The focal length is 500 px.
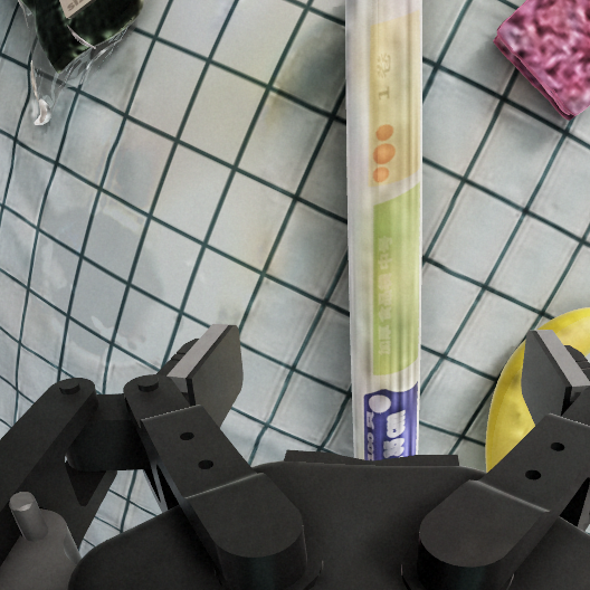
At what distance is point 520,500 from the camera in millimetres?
61

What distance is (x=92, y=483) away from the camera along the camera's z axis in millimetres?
106

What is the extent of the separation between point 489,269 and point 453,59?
0.115m

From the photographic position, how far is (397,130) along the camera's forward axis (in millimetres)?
211

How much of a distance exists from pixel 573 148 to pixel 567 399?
0.183 meters

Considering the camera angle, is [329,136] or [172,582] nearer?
[172,582]

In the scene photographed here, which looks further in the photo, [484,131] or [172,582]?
[484,131]

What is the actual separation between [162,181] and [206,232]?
0.039 metres

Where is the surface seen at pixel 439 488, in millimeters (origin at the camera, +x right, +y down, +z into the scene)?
(22, 32, 75)

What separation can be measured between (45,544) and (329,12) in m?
0.252

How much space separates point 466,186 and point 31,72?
27.4 centimetres

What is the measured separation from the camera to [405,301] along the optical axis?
239 mm

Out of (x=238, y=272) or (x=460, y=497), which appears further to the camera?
(x=238, y=272)

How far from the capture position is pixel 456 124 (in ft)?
0.776

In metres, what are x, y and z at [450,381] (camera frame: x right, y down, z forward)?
(0.091, 0.053, 0.285)

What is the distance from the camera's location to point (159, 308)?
0.308 m

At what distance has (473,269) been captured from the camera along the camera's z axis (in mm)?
260

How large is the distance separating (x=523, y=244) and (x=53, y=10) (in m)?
0.303

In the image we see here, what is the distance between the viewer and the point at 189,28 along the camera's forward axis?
247 mm

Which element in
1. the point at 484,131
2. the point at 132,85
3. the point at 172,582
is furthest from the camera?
the point at 132,85

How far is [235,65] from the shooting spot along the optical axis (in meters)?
0.249

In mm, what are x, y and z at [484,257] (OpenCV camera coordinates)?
(102, -19, 257)

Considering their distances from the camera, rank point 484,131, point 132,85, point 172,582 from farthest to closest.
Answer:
point 132,85 > point 484,131 > point 172,582
